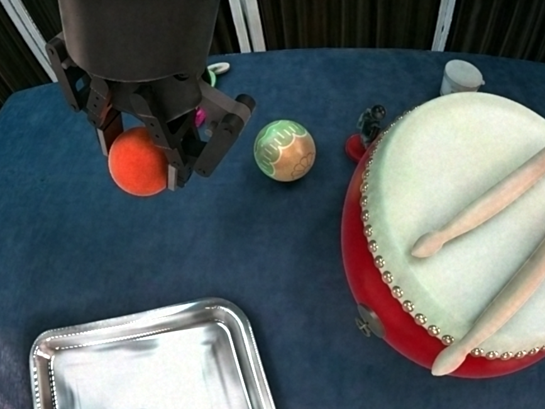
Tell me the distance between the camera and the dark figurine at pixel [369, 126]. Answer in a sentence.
Seen from the camera, the dark figurine at pixel [369, 126] lies at a depth of 0.320 m.
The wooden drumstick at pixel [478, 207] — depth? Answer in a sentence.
In camera coordinates, the wooden drumstick at pixel [478, 207] has a depth of 0.167 m.
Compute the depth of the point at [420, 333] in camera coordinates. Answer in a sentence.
The point at [420, 333] sits 0.178 m from the camera.
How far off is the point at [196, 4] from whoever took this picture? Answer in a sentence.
In camera coordinates, the point at [196, 4] has a depth of 0.101 m.
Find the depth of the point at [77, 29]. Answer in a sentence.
Measured from the camera, the point at [77, 29] is 0.095 m away.
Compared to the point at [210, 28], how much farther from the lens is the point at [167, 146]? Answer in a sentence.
The point at [167, 146] sits deeper in the scene than the point at [210, 28], by 0.053 m.
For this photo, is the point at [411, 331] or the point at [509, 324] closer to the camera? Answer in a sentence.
In the comparison between the point at [411, 331] and the point at [509, 324], the closer to the camera is the point at [509, 324].
